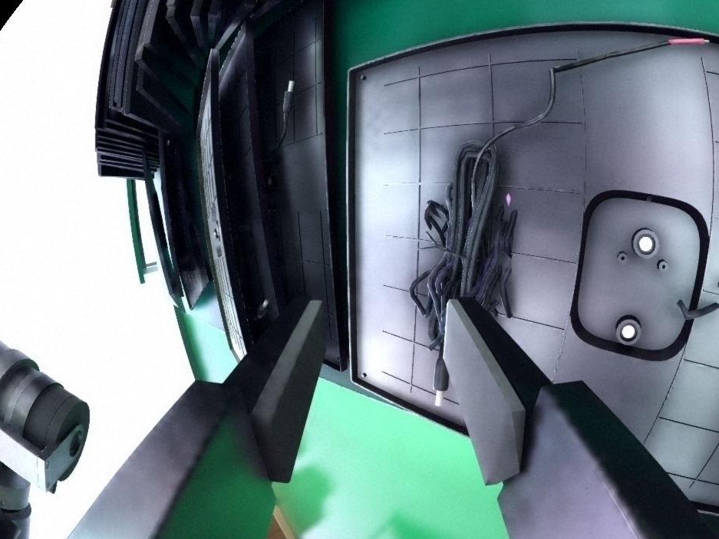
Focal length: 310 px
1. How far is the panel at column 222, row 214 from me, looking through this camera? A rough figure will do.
That's 10 inches.
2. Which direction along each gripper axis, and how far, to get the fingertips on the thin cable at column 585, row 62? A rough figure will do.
It's 4 inches to the right, 4 inches up and 2 inches forward in the gripper's frame.
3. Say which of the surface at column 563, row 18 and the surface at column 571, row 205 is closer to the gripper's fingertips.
The surface at column 571, row 205 is nearest.
